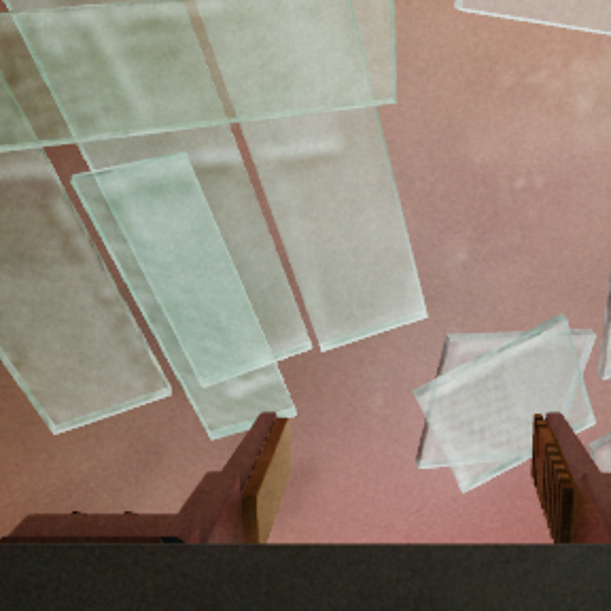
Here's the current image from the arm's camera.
the clear square at <484, 412> camera distance (inches) = 9
the long acrylic plate at <219, 361> real width (inches) = 1
the long acrylic plate at <219, 361> to the clear square at <484, 412> straight line (inches) = 3
depth to the long acrylic plate at <219, 361> (inches) = 7
